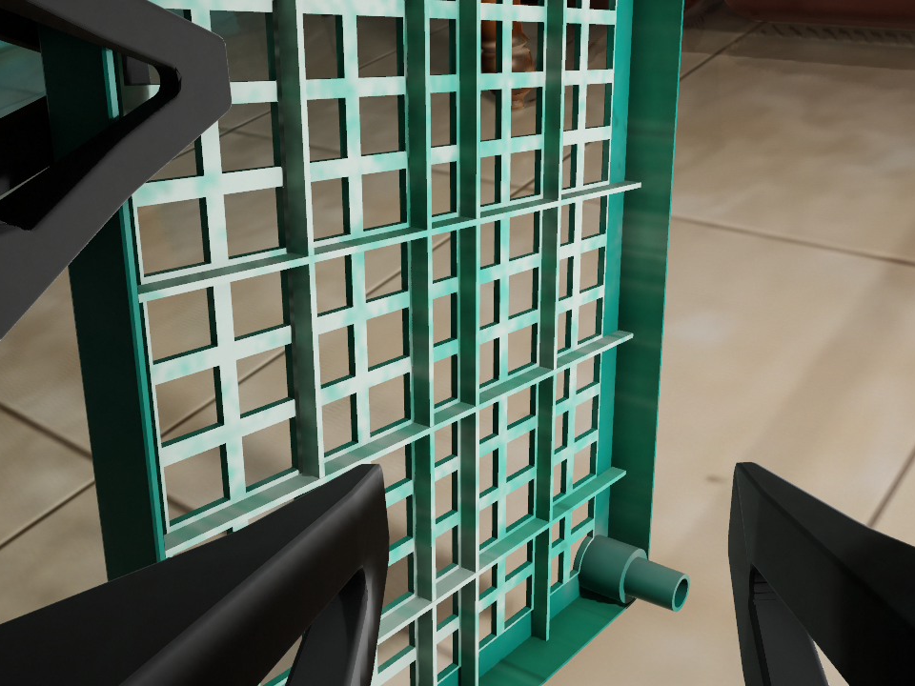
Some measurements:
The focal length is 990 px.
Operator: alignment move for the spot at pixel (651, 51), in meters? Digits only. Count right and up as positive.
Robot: [0.031, 0.014]
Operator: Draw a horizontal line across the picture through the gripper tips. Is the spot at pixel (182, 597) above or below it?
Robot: Below.
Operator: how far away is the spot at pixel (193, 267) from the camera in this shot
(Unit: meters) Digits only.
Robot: 0.224
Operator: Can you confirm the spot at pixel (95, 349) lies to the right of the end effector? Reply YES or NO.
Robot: NO.
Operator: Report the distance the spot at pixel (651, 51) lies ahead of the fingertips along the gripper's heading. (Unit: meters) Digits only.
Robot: 0.264
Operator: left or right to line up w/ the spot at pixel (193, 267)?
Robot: left
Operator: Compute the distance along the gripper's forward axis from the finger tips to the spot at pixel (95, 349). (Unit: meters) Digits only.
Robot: 0.072
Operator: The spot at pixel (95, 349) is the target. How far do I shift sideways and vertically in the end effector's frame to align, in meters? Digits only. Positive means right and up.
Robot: [-0.095, -0.013]
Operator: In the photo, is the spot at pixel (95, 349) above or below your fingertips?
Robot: Above.
